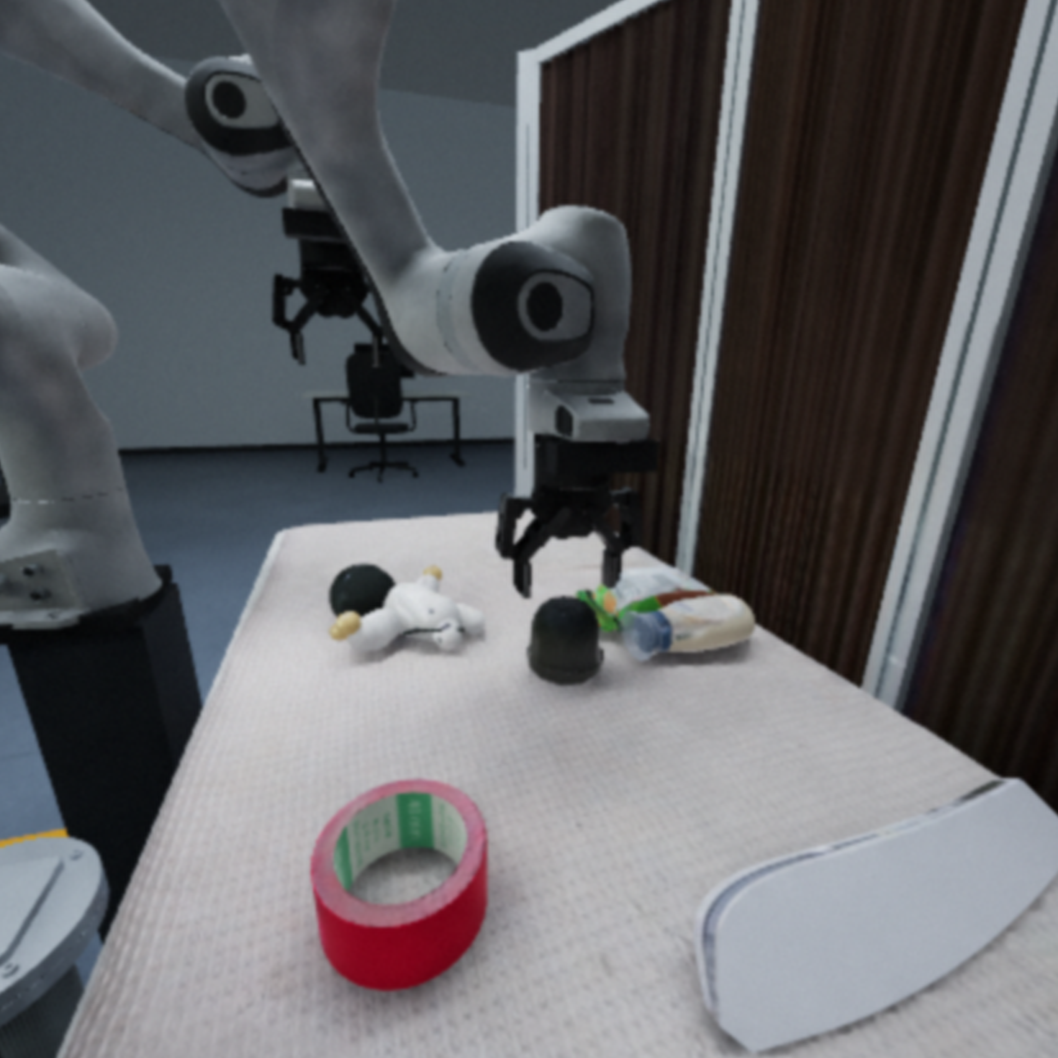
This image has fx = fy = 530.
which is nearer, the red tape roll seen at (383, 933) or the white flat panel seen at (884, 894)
red tape roll

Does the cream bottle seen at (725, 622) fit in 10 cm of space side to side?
yes

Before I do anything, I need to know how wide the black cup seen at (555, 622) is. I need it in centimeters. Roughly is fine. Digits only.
7

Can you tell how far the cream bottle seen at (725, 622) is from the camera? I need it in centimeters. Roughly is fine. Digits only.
59

